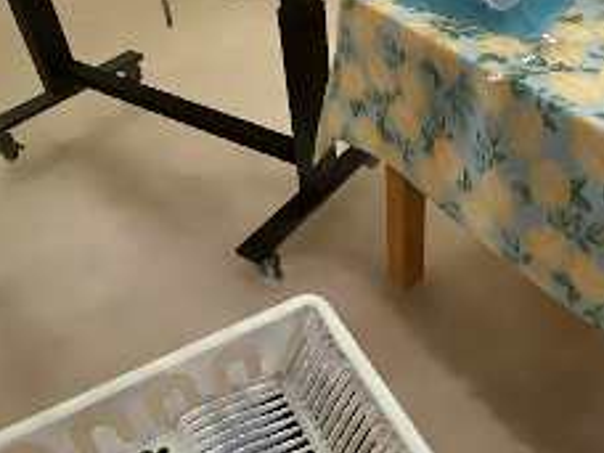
Let me know whether point x=446, y=343 is farther from the camera than 0.91 metres.
yes
Tell me if the white dish rack at x=218, y=438 is nearer to the camera than 0.3 metres.
no
What is the depth value of point x=584, y=99? Answer in a sentence.
The depth is 0.77 metres.
How far is point x=366, y=335 from where the picture was taken? Answer in a sentence.
The camera is 1.47 metres from point x=366, y=335.
Compared with point x=181, y=170, is point x=491, y=345 closer to the camera?
yes
Need the camera-distance difference: point x=207, y=207 minus point x=385, y=11. Tell me briefly.
About 0.87 metres further away.
